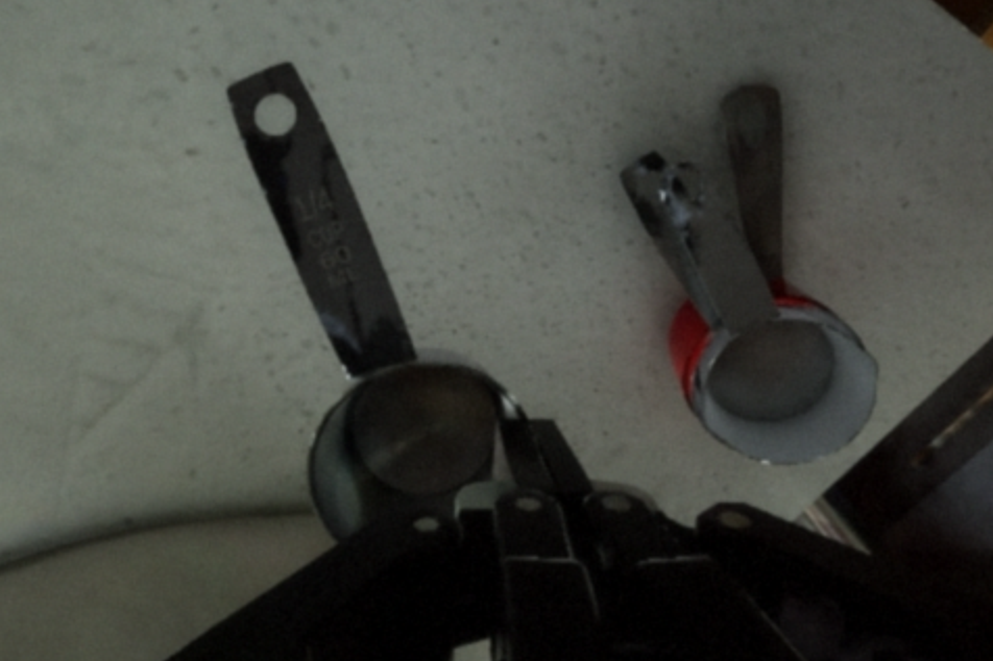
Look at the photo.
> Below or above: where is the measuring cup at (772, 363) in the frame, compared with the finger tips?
Above
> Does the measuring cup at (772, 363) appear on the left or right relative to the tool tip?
Right
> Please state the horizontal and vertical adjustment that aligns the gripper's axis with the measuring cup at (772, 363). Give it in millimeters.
Right by 117 mm, down by 14 mm
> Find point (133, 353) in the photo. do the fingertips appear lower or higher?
Lower
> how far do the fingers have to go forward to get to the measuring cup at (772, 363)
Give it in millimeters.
102 mm
